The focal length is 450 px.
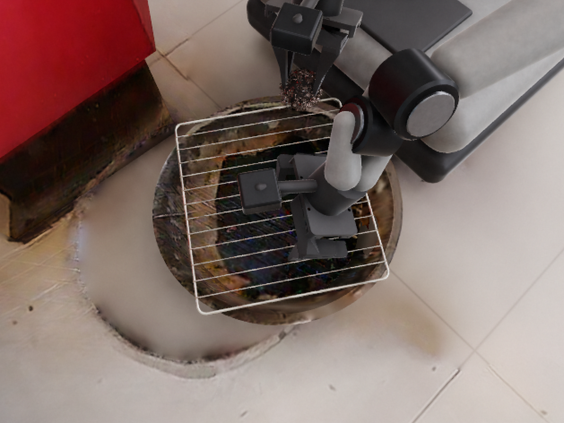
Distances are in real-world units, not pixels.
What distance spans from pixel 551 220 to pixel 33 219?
2.958 ft

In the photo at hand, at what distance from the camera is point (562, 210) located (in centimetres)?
79.7

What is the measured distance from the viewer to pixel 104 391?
2.268 ft

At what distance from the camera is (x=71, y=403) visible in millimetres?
685

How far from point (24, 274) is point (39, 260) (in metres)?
0.03

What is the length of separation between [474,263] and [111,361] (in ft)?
2.02

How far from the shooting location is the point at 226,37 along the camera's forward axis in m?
0.94

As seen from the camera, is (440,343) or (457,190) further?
(457,190)

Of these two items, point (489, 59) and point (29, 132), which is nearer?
point (489, 59)

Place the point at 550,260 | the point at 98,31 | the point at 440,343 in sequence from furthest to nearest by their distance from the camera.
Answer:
the point at 550,260, the point at 440,343, the point at 98,31

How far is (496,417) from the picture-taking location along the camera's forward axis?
26.66 inches

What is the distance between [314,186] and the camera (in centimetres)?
48.9

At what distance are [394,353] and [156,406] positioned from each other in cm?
37.8

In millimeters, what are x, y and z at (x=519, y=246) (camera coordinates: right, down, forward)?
(408, 61, 773)

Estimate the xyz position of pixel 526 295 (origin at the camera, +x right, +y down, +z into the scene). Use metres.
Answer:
(0.404, 0.139, 0.743)

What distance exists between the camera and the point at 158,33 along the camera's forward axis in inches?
37.12

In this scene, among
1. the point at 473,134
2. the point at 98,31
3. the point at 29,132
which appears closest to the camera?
the point at 98,31

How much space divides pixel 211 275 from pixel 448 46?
1.578 feet

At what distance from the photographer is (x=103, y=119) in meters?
0.70

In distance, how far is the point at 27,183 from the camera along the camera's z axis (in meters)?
0.70

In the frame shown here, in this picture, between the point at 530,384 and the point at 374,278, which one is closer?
the point at 374,278

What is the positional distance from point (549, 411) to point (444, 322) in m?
0.19

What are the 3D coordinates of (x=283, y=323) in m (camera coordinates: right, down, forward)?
(0.003, 0.155, 0.619)
